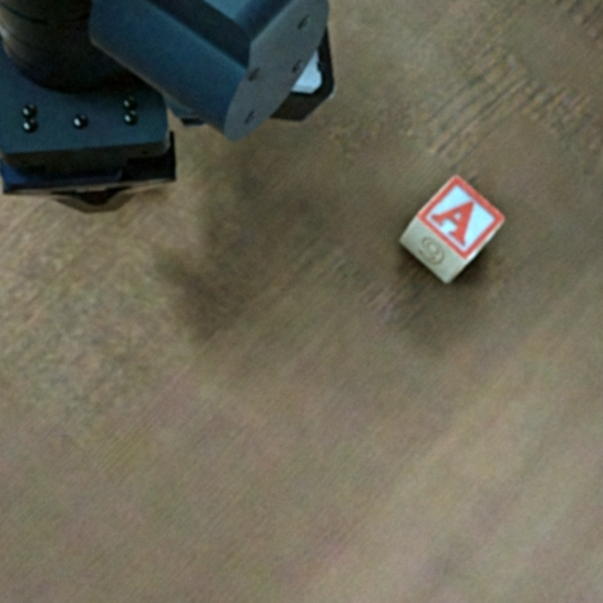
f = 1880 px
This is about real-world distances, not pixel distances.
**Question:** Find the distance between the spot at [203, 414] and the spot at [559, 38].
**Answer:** 26.4 cm.

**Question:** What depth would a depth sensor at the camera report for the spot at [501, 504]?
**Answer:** 83.2 cm.

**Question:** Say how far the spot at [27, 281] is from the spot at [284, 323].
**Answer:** 11.6 cm.

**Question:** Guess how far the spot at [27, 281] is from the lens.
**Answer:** 82.2 cm.

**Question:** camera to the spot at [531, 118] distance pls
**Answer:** 90.2 cm.

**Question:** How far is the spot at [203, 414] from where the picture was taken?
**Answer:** 81.8 cm.

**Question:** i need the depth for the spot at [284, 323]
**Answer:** 84.0 cm.

